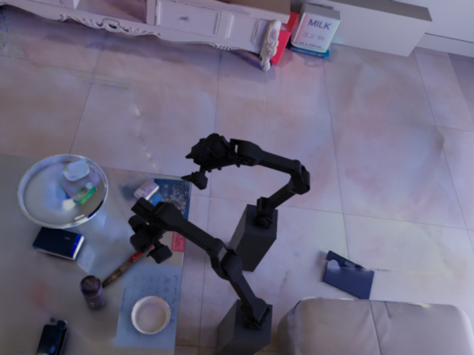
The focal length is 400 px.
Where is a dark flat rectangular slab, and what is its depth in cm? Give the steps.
Pixel: (352, 282)
Opposite edges: (326, 266), (371, 287)
Span in the image = √((371 - 326)² + (287 - 266)²) = 50 px
Real span ≈ 26.1 cm
Depth = focal length × real span / span in the image = 400 × 26.1 / 50 = 208.8 cm
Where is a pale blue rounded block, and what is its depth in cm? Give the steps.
Pixel: (71, 169)
Opposite edges: (72, 161), (80, 178)
Span in the image = √((80 - 72)² + (178 - 161)²) = 19 px
Real span ≈ 7.2 cm
Depth = focal length × real span / span in the image = 400 × 7.2 / 19 = 151.6 cm
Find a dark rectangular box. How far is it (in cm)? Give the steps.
Pixel: (52, 240)
Opposite edges: (37, 235), (80, 247)
Span in the image = √((80 - 37)² + (247 - 235)²) = 45 px
Real span ≈ 15.5 cm
Depth = focal length × real span / span in the image = 400 × 15.5 / 45 = 137.8 cm
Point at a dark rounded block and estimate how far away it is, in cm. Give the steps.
Pixel: (50, 345)
Opposite edges: (41, 335), (64, 341)
Span in the image = √((64 - 41)² + (341 - 335)²) = 24 px
Real span ≈ 7.4 cm
Depth = focal length × real span / span in the image = 400 × 7.4 / 24 = 123.3 cm
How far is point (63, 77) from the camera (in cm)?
250.1
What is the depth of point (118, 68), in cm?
262.8
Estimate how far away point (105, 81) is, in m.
2.551
